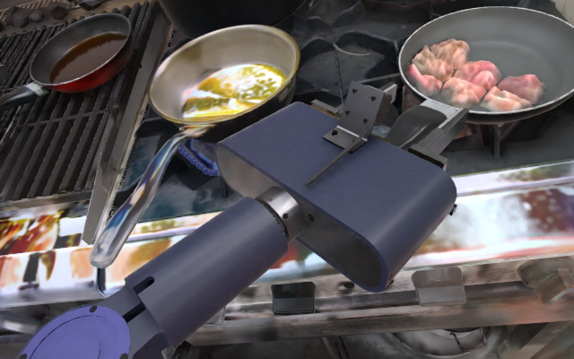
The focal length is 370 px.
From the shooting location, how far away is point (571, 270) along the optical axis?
0.413 meters

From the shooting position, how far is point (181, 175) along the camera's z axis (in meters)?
0.493

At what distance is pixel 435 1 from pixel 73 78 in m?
0.618

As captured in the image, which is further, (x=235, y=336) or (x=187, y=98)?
(x=235, y=336)

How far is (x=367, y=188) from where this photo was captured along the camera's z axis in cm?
23.1

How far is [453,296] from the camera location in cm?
43.7

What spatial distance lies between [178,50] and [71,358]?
1.420 feet

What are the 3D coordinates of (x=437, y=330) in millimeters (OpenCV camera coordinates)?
(335, 337, 832)

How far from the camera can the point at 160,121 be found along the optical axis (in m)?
0.525

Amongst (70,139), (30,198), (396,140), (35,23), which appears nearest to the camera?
(396,140)

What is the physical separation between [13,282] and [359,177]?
475 mm

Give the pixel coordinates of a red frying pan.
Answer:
(90, 48)

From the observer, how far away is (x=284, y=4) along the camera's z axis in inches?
23.00

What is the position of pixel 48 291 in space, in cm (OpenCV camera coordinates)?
(-29.4, 13.8, 46.0)

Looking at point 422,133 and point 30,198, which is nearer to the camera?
point 422,133

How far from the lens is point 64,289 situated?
45.6 centimetres

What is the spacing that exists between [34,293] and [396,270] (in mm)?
461

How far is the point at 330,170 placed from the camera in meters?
0.244
